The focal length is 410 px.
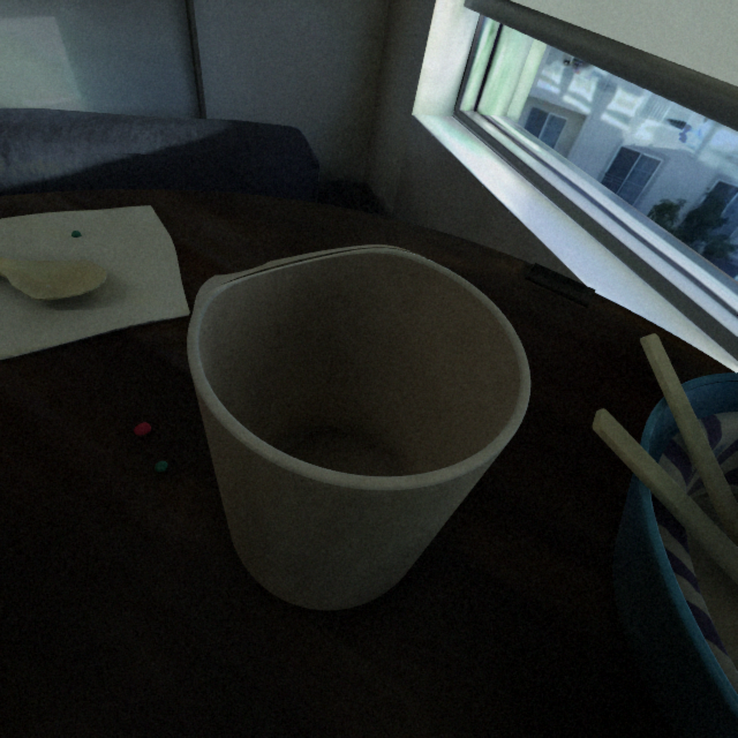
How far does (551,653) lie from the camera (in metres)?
0.15

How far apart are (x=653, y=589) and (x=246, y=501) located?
0.12 meters

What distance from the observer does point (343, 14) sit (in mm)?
1266

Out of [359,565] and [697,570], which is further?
[697,570]

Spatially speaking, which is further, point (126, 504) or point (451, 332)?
point (126, 504)

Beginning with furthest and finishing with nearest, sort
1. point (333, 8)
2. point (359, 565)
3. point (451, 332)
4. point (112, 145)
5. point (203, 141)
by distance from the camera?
point (333, 8) > point (203, 141) > point (112, 145) > point (451, 332) > point (359, 565)

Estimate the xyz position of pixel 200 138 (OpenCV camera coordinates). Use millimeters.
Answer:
(-453, -617, 1102)

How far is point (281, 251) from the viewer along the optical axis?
0.29 meters

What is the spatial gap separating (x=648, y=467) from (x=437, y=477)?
0.09m

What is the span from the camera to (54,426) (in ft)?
0.58

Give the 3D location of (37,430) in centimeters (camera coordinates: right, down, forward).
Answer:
(-14.1, 2.6, 17.5)

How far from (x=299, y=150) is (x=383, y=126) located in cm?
43.0

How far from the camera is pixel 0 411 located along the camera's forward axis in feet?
0.58

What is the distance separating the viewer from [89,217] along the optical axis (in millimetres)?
274

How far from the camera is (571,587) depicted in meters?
0.17

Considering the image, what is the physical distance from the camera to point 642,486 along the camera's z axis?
12.5 centimetres

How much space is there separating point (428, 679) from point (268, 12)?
5.273 ft
